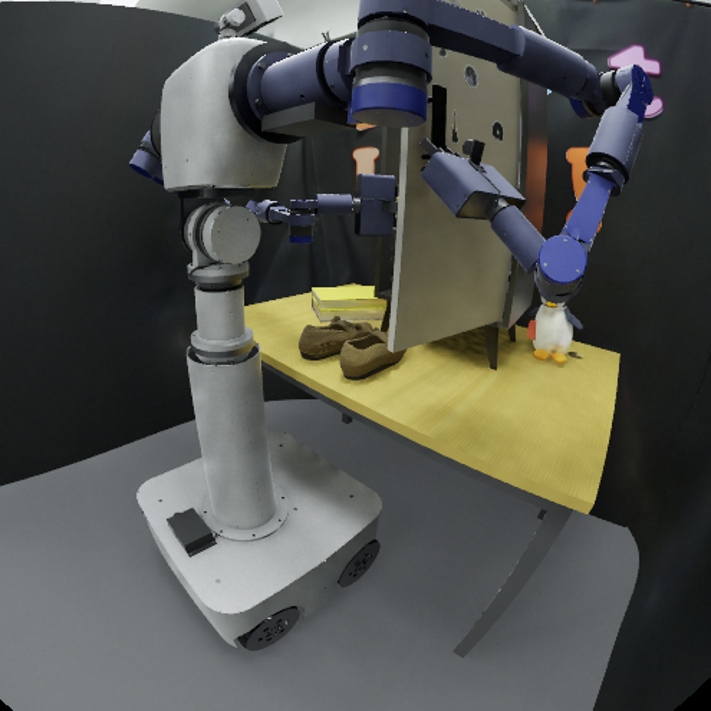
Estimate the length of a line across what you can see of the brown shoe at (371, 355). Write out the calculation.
Real size ≈ 9.2 cm
Opposite edges: (363, 337), (379, 371)
Apparent size = sqrt((379 - 363)^2 + (371 - 337)^2) = 38 px
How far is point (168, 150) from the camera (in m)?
0.58
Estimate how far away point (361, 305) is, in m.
1.20
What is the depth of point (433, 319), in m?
0.67
